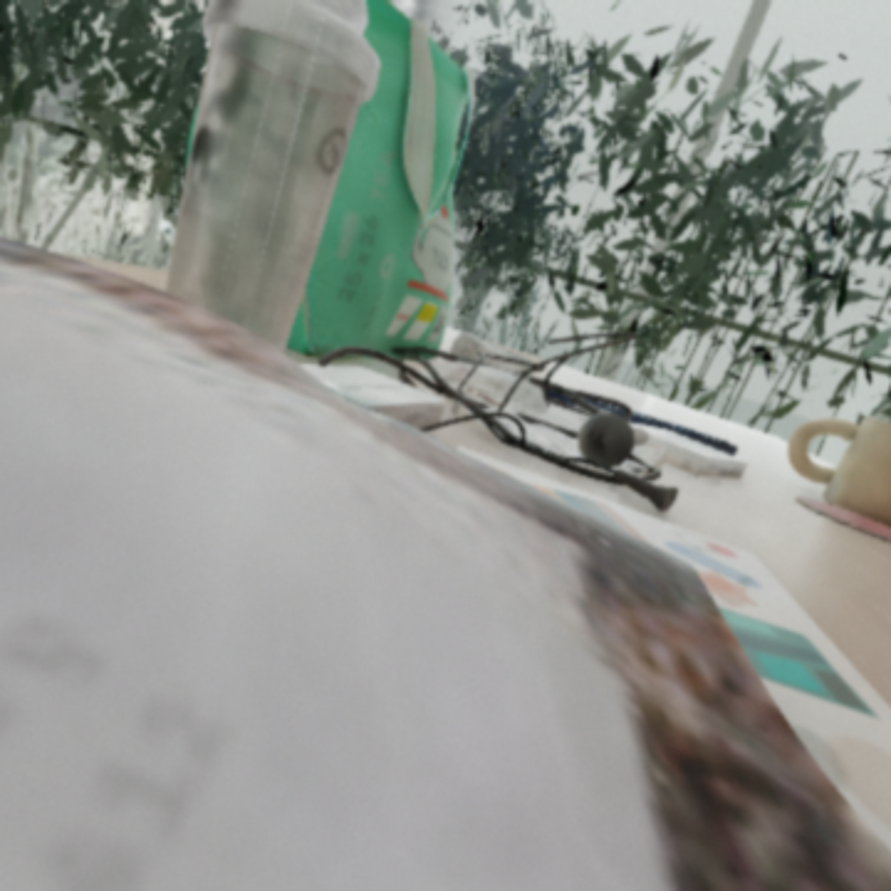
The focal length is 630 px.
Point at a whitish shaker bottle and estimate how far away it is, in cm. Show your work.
Pixel: (221, 241)
Endpoints: (185, 166), (328, 208)
Size in pixels = √((328 - 185)² + (208 - 166)²) = 149 px
Real size ≈ 7.7 cm
Distance = focal length × real size / size in pixels = 630 × 7.7 / 149 = 32.6 cm
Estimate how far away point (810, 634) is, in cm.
22.6
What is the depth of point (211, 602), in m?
0.085
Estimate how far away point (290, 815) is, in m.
0.069
